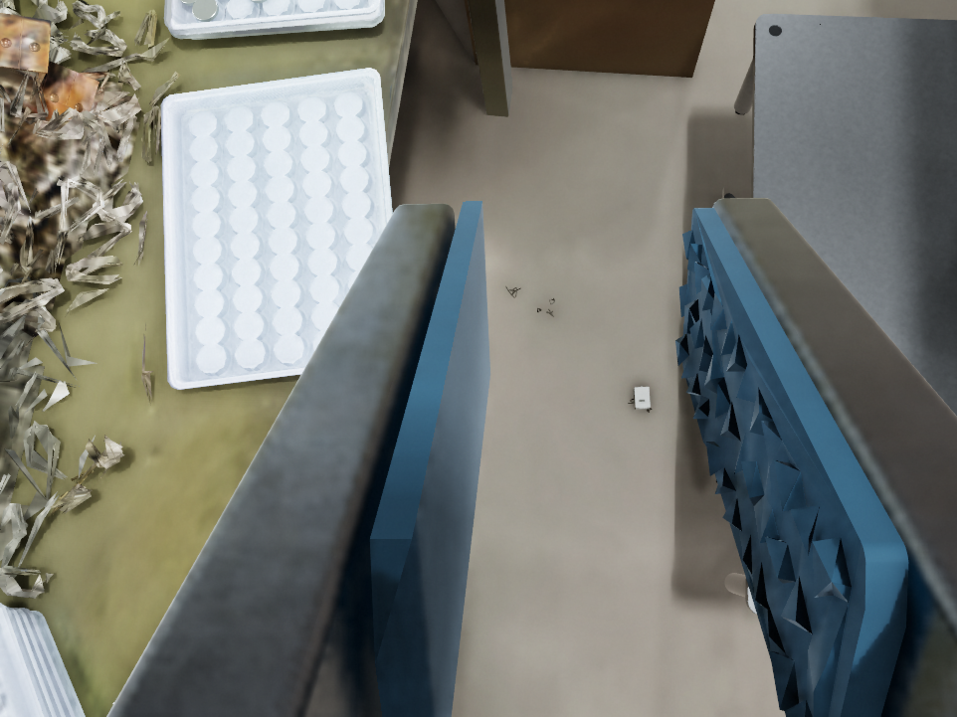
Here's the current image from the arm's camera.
Left of the end effector or right of it, where's the white tray at <299, 26>? Left
Point <171, 121> closer than 200 mm to the fingertips? Answer yes or no. No
What's the forward offset of the white tray at <299, 26> from the fingertips along the tool axis? 308 mm
Point <38, 422>, relative to the gripper: left side or right side? Left
Up or down, and how much, to bring the fingers in line with point <38, 422> in the wrist camera picture? 152 mm down
How far are the fingers' ends from point <65, 204>? 332 mm
What advance is still needed to bring the fingertips level with point <38, 422>? 207 mm
